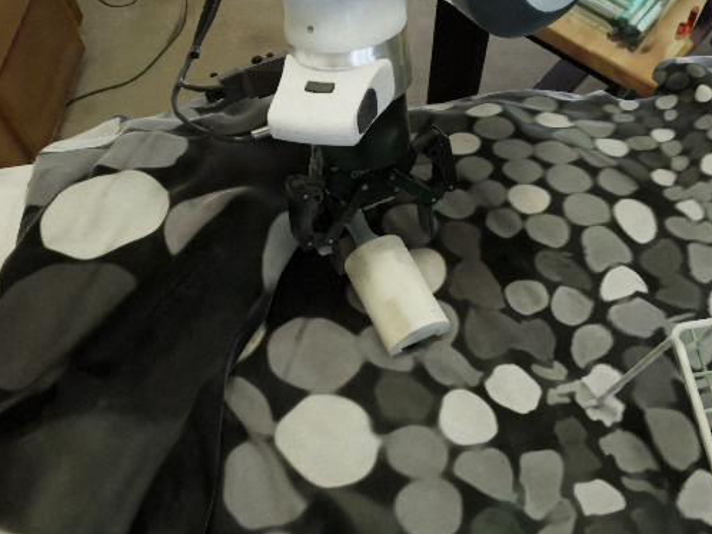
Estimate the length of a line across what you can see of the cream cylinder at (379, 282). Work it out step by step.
Physical span ~ 6.1 cm
Edge pixels: (357, 294), (415, 263)
Span in pixels = sqrt((415 - 357)**2 + (294 - 263)**2) = 66 px
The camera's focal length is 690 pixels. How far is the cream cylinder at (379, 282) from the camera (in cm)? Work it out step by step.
Distance = focal length * physical span / span in pixels = 690 * 6.1 / 66 = 63.8 cm
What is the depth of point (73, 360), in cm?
54.3
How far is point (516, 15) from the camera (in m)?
0.42
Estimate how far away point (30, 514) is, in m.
0.48
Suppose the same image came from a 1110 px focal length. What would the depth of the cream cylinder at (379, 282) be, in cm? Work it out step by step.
Distance = focal length * physical span / span in pixels = 1110 * 6.1 / 66 = 102.6 cm
